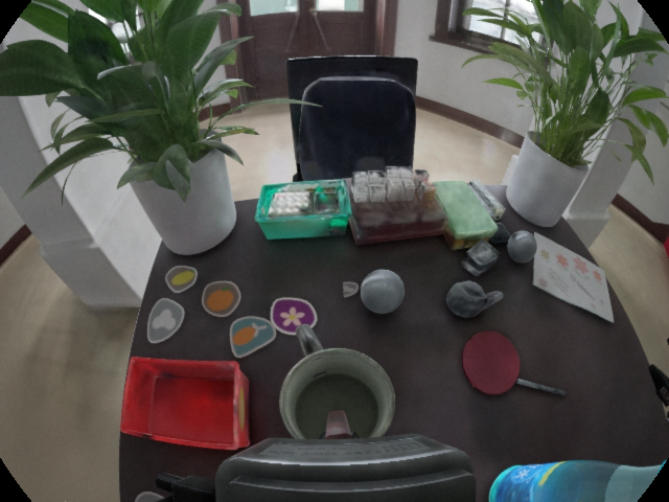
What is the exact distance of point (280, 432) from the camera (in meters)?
0.248

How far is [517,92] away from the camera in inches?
18.67

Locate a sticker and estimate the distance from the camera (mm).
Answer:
(163, 311), 342 mm

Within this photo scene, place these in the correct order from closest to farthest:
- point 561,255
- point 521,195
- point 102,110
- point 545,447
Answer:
point 102,110, point 545,447, point 561,255, point 521,195

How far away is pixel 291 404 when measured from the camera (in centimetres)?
23.9

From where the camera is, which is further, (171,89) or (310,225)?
(310,225)

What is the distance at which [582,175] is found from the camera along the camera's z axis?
351 mm

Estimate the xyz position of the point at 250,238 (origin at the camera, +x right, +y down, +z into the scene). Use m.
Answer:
(-0.141, -0.020, 0.440)

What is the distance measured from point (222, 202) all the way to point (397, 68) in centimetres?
76.6

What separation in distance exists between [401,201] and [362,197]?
71 millimetres

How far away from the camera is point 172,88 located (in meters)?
0.207

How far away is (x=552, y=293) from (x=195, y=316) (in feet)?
1.869

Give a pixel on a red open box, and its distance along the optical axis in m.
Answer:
(168, 406), 0.251 m

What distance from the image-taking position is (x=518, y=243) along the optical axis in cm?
37.6

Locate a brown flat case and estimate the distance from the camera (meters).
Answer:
[425,222], 0.415 meters

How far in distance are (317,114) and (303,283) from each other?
1.858ft

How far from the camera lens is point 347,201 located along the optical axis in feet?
1.372

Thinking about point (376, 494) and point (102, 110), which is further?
point (102, 110)

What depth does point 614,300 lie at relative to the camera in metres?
0.335

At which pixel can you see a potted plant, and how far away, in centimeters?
(536, 175), 41.1 centimeters

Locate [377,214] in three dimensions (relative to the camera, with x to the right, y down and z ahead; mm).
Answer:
(69, -57, 422)
